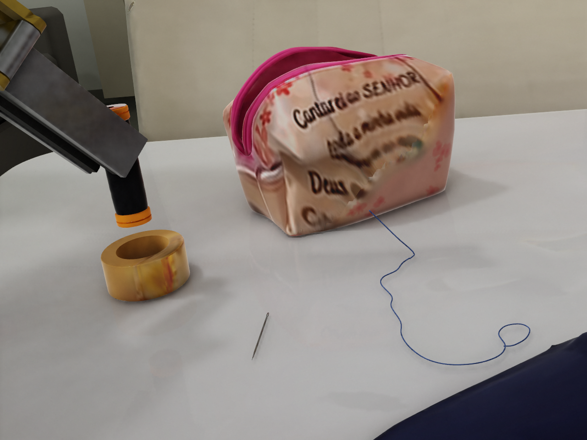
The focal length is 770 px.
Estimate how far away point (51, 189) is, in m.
0.580
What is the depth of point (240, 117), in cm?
49.0
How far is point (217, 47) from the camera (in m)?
0.694
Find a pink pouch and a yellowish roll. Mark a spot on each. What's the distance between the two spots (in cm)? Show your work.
Pink pouch: pixel (324, 102), depth ≈ 42.1 cm
Yellowish roll: pixel (138, 266), depth ≈ 38.7 cm
Offset in the image plane ≈ 12.9 cm
Depth offset = 42.1 - 38.7 = 3.4 cm
Total distance = sqrt(offset in the image plane^2 + depth offset^2) = sqrt(12.9^2 + 3.4^2) = 13.3 cm
